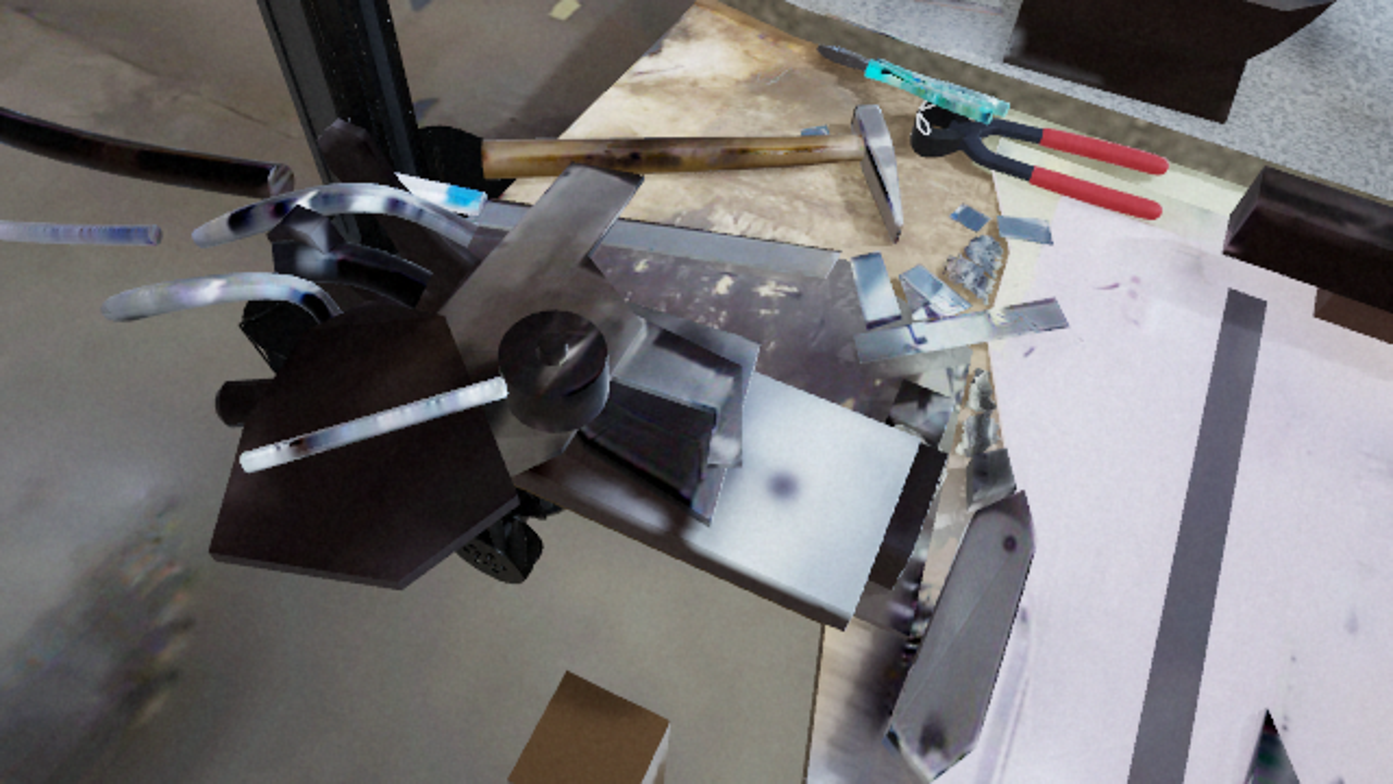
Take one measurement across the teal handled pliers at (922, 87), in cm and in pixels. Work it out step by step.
Physical span ≈ 17.1 cm
Endpoints: (818, 52), (1005, 115)
Apparent span = √((1005 - 818)² + (115 - 52)²) = 197 px
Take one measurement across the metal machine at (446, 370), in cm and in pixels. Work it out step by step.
Physical span ≈ 48.0 cm
Endpoints: (100, 307), (948, 463)
Apparent span = √((948 - 100)² + (463 - 307)²) = 862 px
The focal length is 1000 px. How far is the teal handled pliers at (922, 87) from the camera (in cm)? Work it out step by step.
Distance from the camera = focal length × physical span / apparent span = 1000 × 17.1 / 197 = 86.8 cm
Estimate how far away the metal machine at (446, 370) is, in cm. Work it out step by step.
Distance from the camera = focal length × physical span / apparent span = 1000 × 48.0 / 862 = 55.7 cm
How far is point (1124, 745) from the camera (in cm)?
56.8
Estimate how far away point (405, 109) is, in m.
1.48
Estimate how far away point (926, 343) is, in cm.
71.3
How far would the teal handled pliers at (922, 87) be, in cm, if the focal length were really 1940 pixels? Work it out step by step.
Distance from the camera = focal length × physical span / apparent span = 1940 × 17.1 / 197 = 168.4 cm
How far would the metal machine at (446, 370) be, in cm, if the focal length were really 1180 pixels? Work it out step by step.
Distance from the camera = focal length × physical span / apparent span = 1180 × 48.0 / 862 = 65.7 cm
